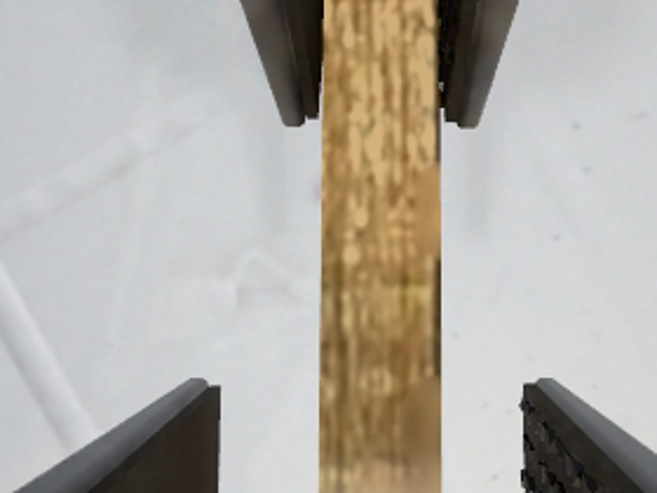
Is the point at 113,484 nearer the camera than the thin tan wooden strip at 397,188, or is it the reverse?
point at 113,484
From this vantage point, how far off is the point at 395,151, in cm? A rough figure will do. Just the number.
11
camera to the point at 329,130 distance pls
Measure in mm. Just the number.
108
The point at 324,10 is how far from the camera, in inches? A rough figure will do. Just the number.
4
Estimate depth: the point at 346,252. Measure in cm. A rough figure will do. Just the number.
11
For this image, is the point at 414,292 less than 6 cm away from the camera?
Nope
